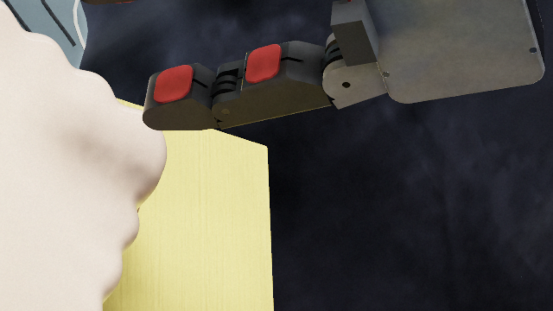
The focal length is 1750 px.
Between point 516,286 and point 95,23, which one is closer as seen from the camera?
point 516,286

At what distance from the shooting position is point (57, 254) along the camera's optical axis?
51.14 inches

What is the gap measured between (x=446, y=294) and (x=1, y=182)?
75.4 cm

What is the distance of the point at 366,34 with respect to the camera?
3.884 feet

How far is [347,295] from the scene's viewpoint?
2.05m

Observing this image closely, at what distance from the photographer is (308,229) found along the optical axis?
2120 mm

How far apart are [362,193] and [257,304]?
0.47 metres

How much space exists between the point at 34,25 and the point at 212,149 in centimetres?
95.8

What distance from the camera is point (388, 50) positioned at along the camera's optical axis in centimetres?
122.4

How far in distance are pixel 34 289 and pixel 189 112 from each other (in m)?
0.17

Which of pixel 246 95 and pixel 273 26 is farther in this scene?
pixel 273 26

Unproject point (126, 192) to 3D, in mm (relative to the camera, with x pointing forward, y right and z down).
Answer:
(1367, -117, 29)

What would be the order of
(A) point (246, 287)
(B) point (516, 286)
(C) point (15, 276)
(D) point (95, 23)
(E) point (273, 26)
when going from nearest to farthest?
1. (C) point (15, 276)
2. (A) point (246, 287)
3. (B) point (516, 286)
4. (E) point (273, 26)
5. (D) point (95, 23)

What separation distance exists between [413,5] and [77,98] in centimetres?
31.0

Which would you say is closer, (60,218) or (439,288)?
(60,218)

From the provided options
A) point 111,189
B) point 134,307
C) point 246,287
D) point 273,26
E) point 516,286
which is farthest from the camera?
point 273,26

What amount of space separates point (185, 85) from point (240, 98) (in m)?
0.04

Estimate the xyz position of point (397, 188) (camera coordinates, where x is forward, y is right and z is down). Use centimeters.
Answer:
(202.4, 14.0, 3.8)

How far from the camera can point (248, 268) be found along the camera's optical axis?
1.63 meters

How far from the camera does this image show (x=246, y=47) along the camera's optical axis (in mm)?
2251

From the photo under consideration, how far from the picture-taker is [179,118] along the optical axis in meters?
1.30

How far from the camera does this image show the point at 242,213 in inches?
64.88

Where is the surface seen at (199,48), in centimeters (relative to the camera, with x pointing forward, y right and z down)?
(232.3, -10.3, -14.2)
